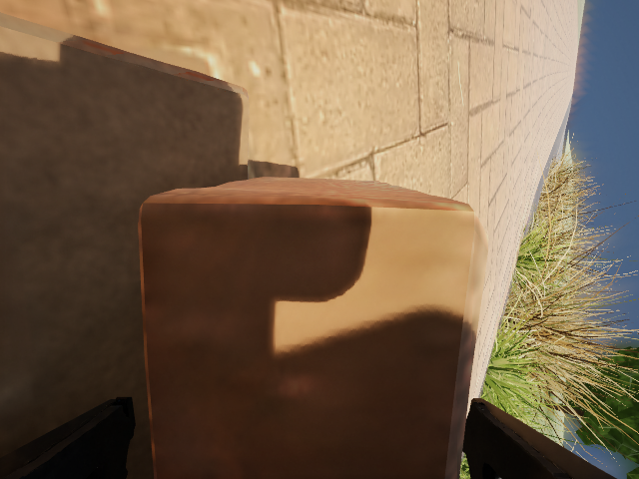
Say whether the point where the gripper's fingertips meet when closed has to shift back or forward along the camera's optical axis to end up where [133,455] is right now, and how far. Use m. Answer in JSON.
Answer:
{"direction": "forward", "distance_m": 0.017}

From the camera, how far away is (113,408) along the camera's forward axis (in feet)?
0.27

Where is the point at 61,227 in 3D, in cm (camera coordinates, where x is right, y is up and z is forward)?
(-6.0, 0.3, 8.3)

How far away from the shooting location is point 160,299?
0.05m

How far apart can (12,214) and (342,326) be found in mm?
74

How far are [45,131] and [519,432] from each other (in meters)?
0.12

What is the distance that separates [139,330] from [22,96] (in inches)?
2.49

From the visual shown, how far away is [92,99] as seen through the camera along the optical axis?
3.37 inches

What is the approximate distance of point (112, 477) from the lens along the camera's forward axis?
7.9 cm

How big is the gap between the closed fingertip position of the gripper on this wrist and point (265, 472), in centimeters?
3.4

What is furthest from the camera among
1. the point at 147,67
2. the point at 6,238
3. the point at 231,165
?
the point at 231,165

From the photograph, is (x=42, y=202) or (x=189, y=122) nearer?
(x=42, y=202)

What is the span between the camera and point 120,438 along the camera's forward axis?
8.3 centimetres

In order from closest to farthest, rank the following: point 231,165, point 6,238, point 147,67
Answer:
point 6,238 < point 147,67 < point 231,165

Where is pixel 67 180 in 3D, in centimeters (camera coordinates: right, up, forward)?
(-5.8, 1.4, 8.3)

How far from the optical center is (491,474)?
79 millimetres

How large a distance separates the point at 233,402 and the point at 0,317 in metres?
0.06

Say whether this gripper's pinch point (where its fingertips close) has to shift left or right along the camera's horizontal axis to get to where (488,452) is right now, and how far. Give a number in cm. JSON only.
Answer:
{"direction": "right", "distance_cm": 4.1}

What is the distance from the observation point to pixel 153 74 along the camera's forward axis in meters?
0.10

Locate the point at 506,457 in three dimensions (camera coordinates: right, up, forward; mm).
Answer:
(36, -42, 69)

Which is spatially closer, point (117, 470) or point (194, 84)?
point (117, 470)

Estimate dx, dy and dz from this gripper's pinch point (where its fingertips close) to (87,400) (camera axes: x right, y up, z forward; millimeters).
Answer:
(-55, 3, 4)

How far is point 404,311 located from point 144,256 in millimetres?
37

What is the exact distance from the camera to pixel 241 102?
124 mm

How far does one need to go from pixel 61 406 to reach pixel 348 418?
0.08 m

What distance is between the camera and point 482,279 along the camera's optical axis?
53mm
